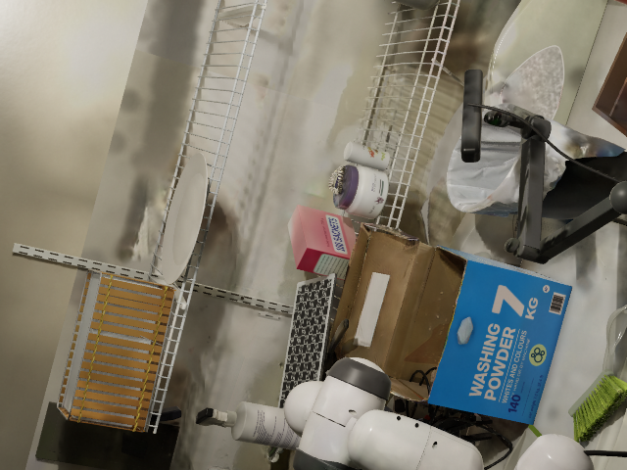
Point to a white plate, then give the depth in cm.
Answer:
(178, 240), 227.3 cm

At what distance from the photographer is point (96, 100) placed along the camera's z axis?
2429mm

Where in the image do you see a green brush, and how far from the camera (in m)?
(602, 398), 1.973 m

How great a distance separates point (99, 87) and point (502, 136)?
0.885 metres

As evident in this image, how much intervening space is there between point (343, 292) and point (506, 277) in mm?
368

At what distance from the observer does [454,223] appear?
274.1 centimetres

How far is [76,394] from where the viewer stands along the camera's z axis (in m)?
2.137

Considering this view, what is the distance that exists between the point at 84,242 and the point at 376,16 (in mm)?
857

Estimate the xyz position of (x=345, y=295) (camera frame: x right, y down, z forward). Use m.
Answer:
(0.067, 0.126, 2.332)

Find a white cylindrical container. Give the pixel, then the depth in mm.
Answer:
(368, 160), 2374 mm

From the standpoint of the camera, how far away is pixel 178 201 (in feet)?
7.661

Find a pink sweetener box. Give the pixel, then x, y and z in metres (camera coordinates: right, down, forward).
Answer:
(323, 235), at (0.022, 0.001, 2.416)

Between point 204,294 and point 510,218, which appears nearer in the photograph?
point 510,218

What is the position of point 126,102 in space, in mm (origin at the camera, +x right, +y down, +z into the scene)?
(-412, -293, 2451)

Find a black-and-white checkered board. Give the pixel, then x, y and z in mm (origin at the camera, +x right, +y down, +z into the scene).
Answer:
[313, 343], at (-1, 234, 2399)

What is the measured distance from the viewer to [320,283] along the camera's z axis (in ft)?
7.988

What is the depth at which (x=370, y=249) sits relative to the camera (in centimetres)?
233.8

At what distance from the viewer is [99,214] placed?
2.461 m

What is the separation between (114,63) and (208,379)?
0.754 m

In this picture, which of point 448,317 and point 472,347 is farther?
point 448,317

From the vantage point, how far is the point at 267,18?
2.529 meters

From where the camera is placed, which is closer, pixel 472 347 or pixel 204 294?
pixel 472 347
